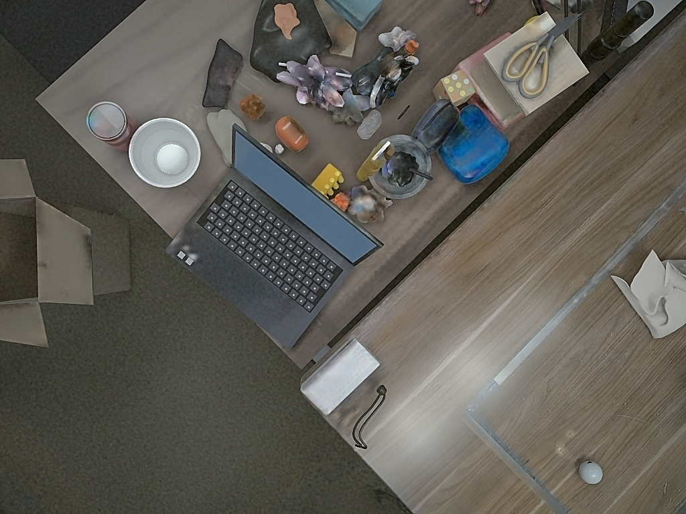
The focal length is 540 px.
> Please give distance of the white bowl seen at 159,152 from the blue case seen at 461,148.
62.5 centimetres.
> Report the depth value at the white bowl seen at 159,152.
110.8 centimetres.
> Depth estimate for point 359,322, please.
106.5 centimetres.
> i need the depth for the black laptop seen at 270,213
111.3 centimetres.
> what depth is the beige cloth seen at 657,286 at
106.5 centimetres.
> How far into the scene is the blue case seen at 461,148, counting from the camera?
111.0 centimetres.
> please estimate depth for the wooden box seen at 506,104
104.4 centimetres.
